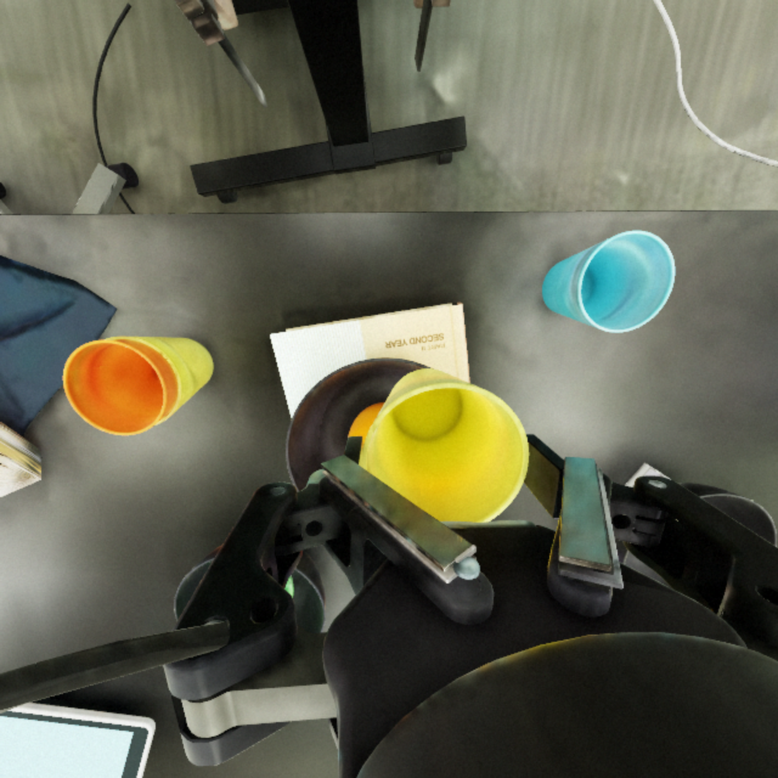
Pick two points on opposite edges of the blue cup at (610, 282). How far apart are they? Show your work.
True size ≈ 7.8 cm
Edges: (593, 246), (632, 329)
Size in the image = √((632 − 593)² + (329 − 246)²) = 92 px
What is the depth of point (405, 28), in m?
0.854
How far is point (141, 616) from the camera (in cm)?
44.4
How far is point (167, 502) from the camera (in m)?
0.397
